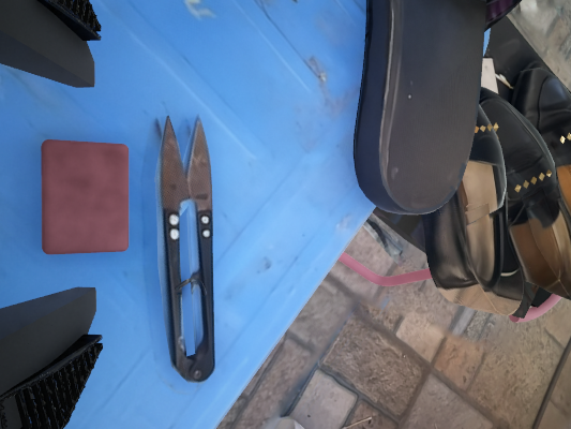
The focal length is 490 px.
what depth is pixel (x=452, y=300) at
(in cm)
About 57.7 cm from the camera.
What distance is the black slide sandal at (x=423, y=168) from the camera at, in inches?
Somewhere near 12.4 in.
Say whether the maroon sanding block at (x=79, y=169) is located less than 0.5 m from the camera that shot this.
Yes.
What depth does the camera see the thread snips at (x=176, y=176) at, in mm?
250 mm.
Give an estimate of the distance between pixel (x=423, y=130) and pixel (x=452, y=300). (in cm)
It comes to 32.5 cm.
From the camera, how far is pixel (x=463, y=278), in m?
Its depth is about 0.536 m.
